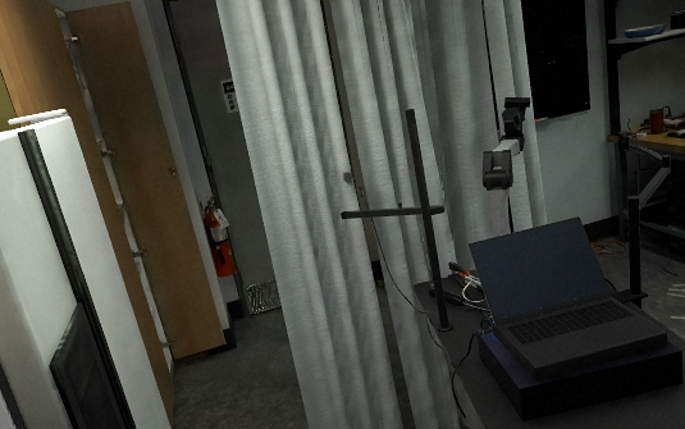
Q1. Which has the lower depth value, the fire extinguisher located at column 214, row 224 or the laptop located at column 571, row 310?
A1. the laptop

Q2. Tell me the distance from the viewpoint to the spot at pixel column 406, row 23. Give it in meters. Roughly is fine.
A2. 2.1 m

Q3. What's the z-distance of the black box located at column 520, row 393 from the camera in meters? Roughly is fine.
A3. 1.3 m

Q4. depth from camera for the open wooden door located at column 136, row 163
Give it in meters. Roughly is fine.
A4. 3.0 m

Q5. Quick one: depth of the spot at pixel column 403, row 182 in meters? Roughly is fine.
A5. 2.2 m

Q6. Which lies at a shorter distance from the camera: the spot at pixel column 324, row 396 or the spot at pixel column 345, row 95?
A6. the spot at pixel column 324, row 396

